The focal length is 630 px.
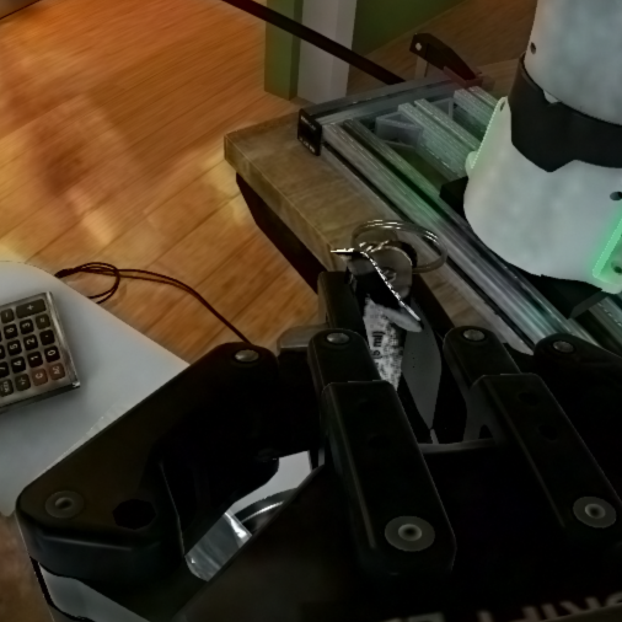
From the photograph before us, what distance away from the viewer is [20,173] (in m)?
1.775

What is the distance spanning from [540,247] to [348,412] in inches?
16.37

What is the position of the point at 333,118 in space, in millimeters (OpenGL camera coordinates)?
(24, 193, -619)

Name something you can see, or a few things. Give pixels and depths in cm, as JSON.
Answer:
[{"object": "silver calculator", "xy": [37, 363], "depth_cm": 45.3}]

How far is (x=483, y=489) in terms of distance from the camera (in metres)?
0.088

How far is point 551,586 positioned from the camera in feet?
0.231

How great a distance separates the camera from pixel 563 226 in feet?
1.477

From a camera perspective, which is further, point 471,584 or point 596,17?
point 596,17

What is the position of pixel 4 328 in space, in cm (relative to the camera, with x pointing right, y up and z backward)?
(-24.7, -1.3, -47.1)

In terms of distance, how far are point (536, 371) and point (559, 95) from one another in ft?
1.088

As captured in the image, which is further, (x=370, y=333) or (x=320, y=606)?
(x=370, y=333)

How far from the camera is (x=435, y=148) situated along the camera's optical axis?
2.116 ft

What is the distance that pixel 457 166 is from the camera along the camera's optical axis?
62.8 cm

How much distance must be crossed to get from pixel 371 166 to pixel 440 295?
0.137m

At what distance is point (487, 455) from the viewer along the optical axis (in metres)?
0.096

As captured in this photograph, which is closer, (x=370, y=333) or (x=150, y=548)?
(x=150, y=548)

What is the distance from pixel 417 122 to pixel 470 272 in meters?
0.209

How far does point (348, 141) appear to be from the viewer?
59.2cm
